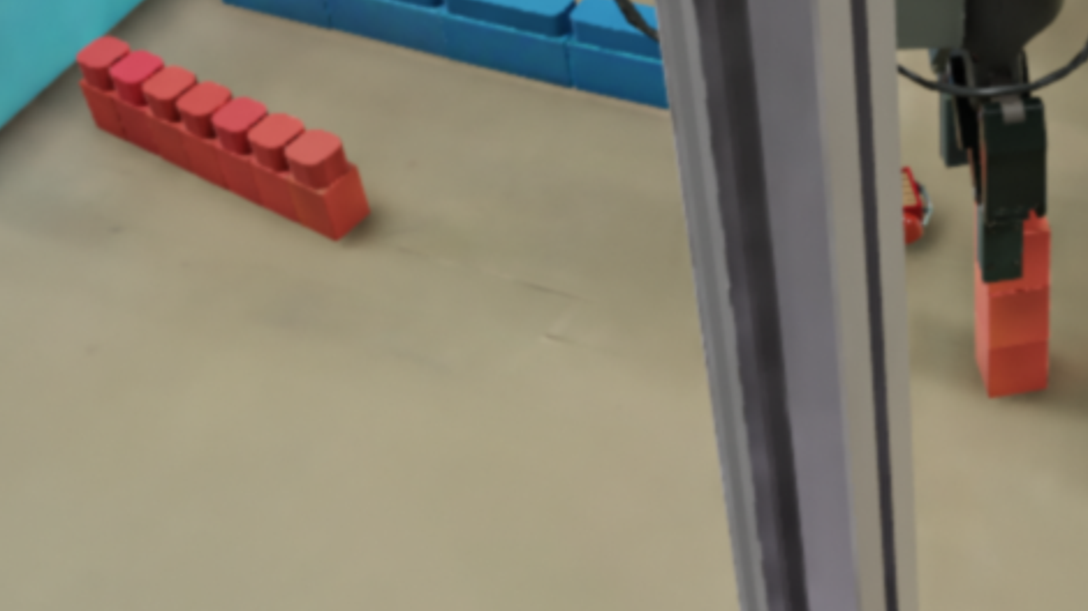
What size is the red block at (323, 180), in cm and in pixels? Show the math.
Physical span ≈ 6.7 cm
Edges: (307, 132), (342, 236)
Span in the image = √((342 − 307)² + (236 − 132)²) = 110 px
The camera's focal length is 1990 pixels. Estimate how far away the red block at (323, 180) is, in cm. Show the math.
Depth = focal length × physical span / span in the image = 1990 × 6.7 / 110 = 121.2 cm
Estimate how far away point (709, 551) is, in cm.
100.8
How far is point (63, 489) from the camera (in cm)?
108.9
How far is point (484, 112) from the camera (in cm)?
128.7
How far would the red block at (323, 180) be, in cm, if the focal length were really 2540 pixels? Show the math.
Depth = focal length × physical span / span in the image = 2540 × 6.7 / 110 = 154.7 cm
